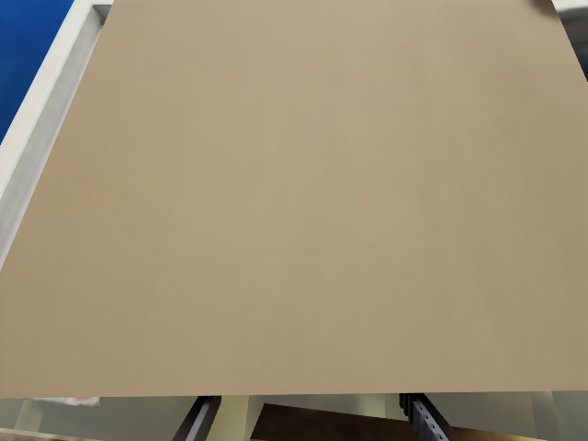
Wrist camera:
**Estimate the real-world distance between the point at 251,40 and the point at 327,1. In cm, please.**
About 6.5 cm

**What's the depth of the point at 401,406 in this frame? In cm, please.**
About 10.1 cm

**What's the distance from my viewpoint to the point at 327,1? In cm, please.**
About 14.6 cm

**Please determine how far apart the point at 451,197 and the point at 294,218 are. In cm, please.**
About 8.4 cm

